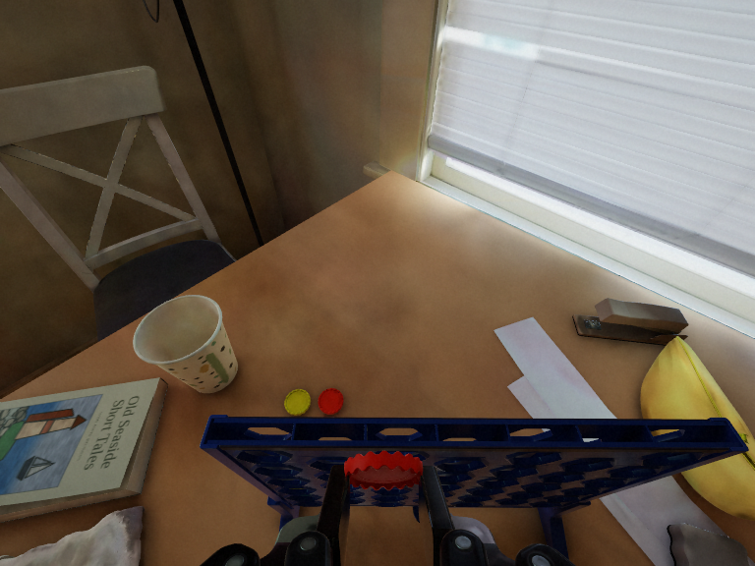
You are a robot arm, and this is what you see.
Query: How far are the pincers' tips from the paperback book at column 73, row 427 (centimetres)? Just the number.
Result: 41.4
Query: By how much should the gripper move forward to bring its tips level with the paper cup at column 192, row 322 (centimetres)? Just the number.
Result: 27.2
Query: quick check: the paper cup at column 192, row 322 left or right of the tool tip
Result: left
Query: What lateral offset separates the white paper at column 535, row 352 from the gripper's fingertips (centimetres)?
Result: 22.0 to the right
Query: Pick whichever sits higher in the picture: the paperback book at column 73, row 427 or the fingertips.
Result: the paperback book at column 73, row 427
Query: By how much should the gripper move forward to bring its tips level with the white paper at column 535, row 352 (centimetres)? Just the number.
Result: 32.5
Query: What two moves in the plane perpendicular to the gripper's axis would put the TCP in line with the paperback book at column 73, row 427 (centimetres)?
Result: 33.9 to the left, 7.5 down
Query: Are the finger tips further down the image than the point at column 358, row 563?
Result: no
